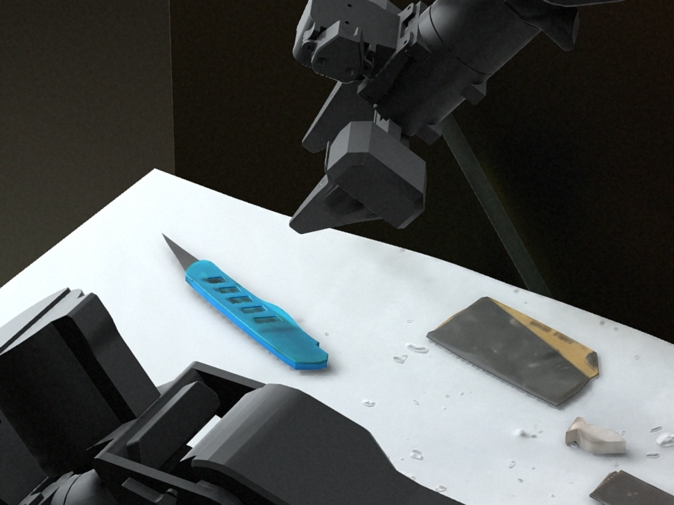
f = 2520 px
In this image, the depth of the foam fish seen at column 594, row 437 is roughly 1.8 meters.
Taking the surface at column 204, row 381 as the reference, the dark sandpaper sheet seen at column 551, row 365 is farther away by 0.8 meters.
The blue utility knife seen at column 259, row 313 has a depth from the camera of 1.9 meters.
